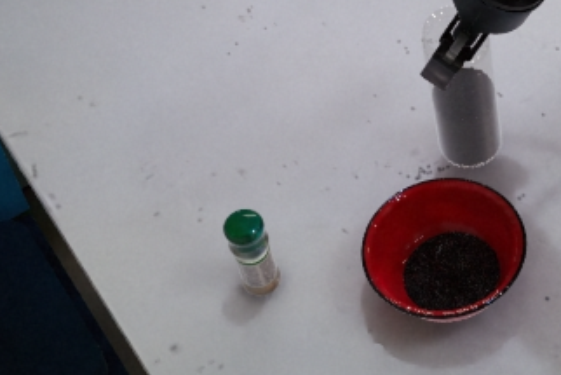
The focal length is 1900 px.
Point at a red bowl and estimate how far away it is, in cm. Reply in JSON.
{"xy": [466, 206], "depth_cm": 185.7}
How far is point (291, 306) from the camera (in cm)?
184.7
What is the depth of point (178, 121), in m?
2.007
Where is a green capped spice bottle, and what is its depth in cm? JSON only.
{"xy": [256, 272], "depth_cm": 182.7}
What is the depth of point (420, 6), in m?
2.071
